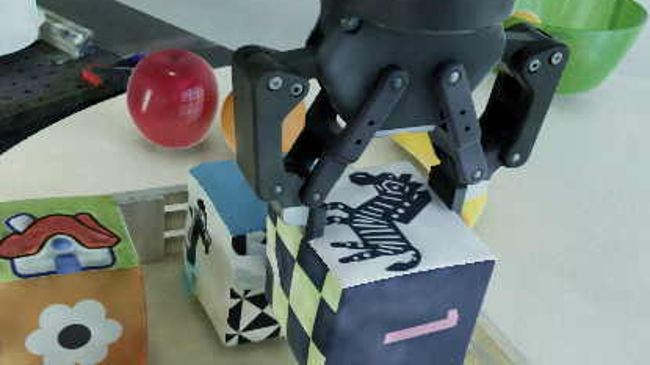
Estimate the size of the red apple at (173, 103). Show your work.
True size: about 8.1 cm
Opposite edges: (173, 48), (173, 148)
Apparent size = 148 - 48 = 100 px
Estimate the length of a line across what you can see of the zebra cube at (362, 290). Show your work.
True size: about 9.7 cm
Opposite edges: (289, 345), (460, 218)
Apparent size = sqrt((460 - 289)^2 + (345 - 218)^2) = 213 px
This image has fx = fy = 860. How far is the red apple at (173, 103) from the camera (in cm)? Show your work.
Distance from the camera = focal length * true size / apparent size = 860 * 8.1 / 100 = 69.7 cm
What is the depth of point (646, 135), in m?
0.767
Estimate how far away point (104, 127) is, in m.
0.740
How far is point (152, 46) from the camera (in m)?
1.085
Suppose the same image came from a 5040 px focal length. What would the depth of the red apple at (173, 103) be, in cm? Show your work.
Distance from the camera = focal length * true size / apparent size = 5040 * 8.1 / 100 = 408.2 cm
